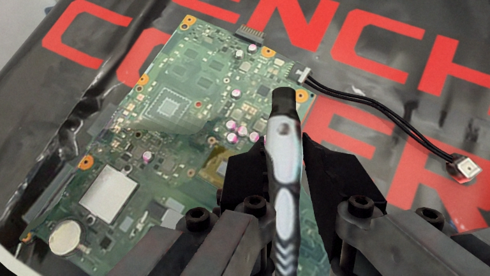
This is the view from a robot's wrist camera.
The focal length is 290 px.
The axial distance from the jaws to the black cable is 3.1 centimeters.
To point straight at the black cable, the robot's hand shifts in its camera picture down.
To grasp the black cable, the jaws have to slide right.
